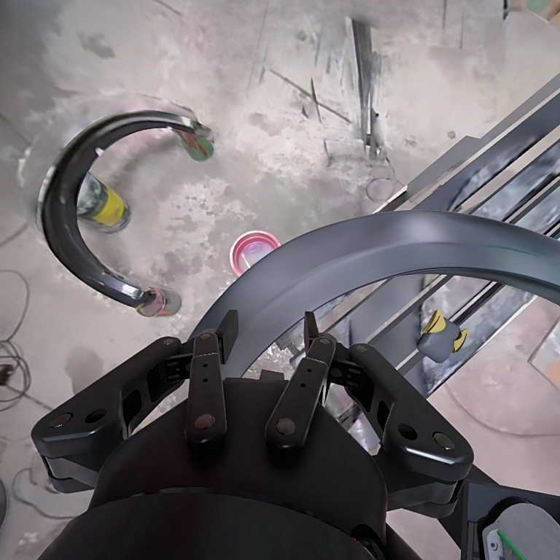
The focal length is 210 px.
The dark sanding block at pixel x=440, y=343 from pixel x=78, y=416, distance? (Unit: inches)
18.0 in.

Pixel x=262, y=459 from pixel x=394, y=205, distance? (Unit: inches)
25.8 in.

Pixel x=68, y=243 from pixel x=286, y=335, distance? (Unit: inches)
47.6 in.

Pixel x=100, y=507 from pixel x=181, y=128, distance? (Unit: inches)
57.3 in.

